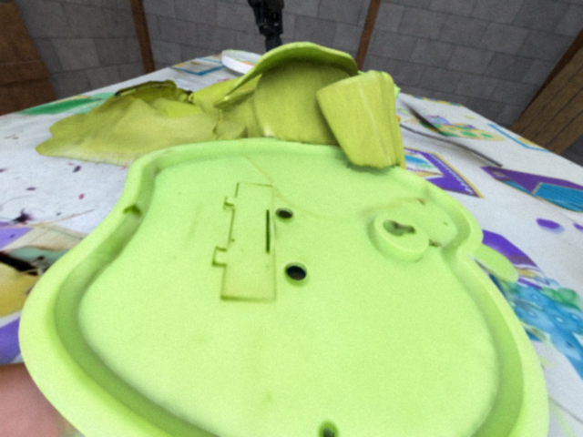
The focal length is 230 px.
Prompt: Need depth of point (311,248) from the camera.
Response: 95 mm

Prompt: Need depth of the green rag seen at (269,102) from the camera.
Response: 149 mm

Prompt: Need depth of point (88,391) from the camera.
Response: 48 mm

Prompt: Need depth of point (497,140) from the camera.
Response: 377 mm

Prompt: Need depth of point (133,127) from the camera.
Response: 177 mm

Prompt: Need depth of point (239,238) from the camera.
Response: 91 mm

Prompt: Is point (423,355) nearer the camera than point (247,188), or is it the reverse?
Response: point (423,355)

Prompt: how far apart point (311,248) and the green rag seen at (269,102)
Response: 104 mm

